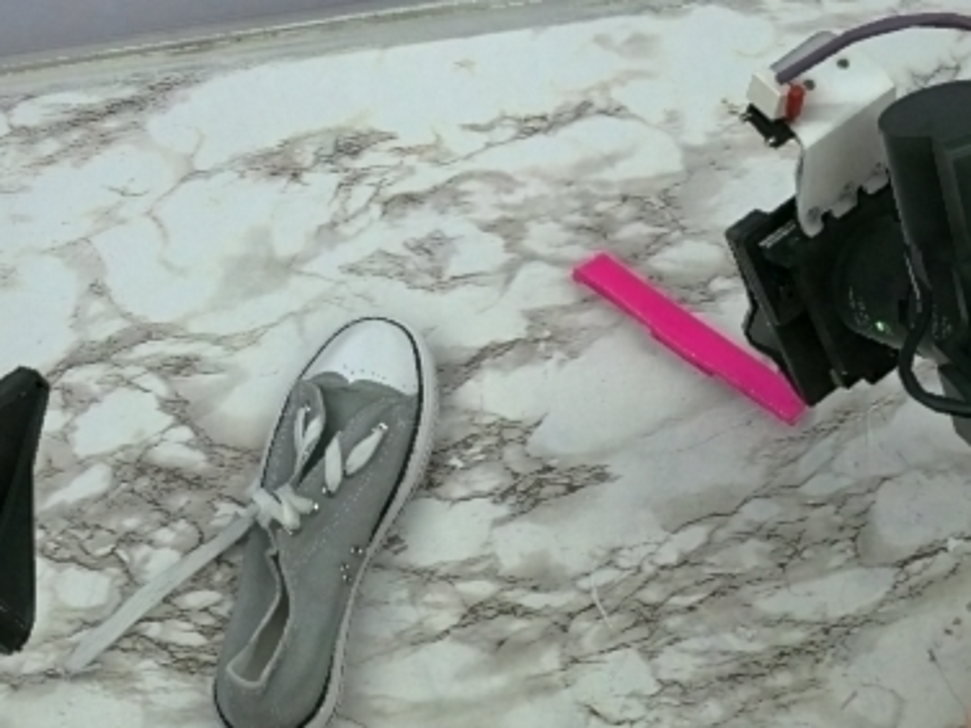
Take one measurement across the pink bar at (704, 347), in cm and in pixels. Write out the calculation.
Real span ≈ 15.7 cm
Endpoints: (584, 264), (800, 414)
Span in the image = √((800 - 584)² + (414 - 264)²) = 263 px
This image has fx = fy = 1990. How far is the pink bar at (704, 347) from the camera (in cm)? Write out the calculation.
Depth = focal length · real span / span in the image = 1990 · 15.7 / 263 = 118.8 cm
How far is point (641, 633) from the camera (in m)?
1.07
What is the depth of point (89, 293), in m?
1.20
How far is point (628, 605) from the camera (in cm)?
107.5
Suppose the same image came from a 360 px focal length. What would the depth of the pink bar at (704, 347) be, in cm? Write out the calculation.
Depth = focal length · real span / span in the image = 360 · 15.7 / 263 = 21.5 cm
